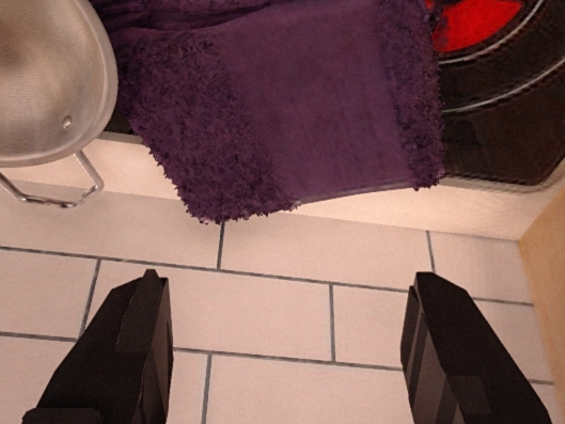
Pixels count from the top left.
[request] The purple folded cloth at (221, 73): more than 0.3m from the lens or not? Reply YES or NO.
[reply] NO
[request] Looking at this photo, what's the depth of point (250, 253)? A rough figure will do.
[reply] Somewhere near 0.27m.
[request] Please tell me the depth of point (372, 51) as seen from the camera. A rough figure will do.
[reply] Maybe 0.18m.
